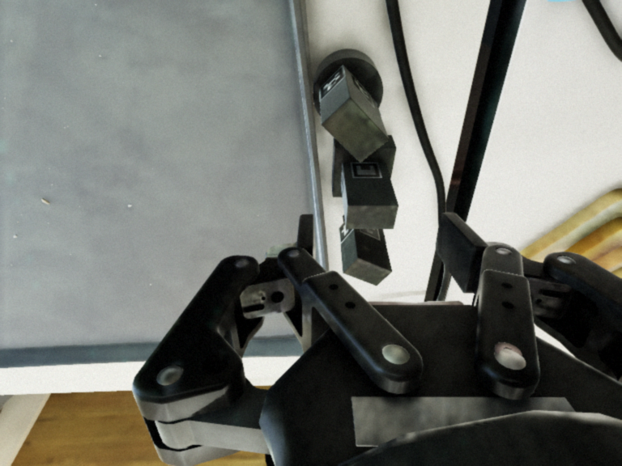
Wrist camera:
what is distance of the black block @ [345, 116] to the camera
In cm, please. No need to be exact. around 16 centimetres
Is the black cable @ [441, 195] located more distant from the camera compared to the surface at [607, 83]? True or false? true
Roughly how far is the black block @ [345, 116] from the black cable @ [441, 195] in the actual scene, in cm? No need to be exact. around 14 centimetres
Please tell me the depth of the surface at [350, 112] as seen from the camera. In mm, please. around 158 millimetres
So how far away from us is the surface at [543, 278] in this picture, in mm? around 114 millimetres
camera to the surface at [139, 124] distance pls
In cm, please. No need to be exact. around 23 centimetres
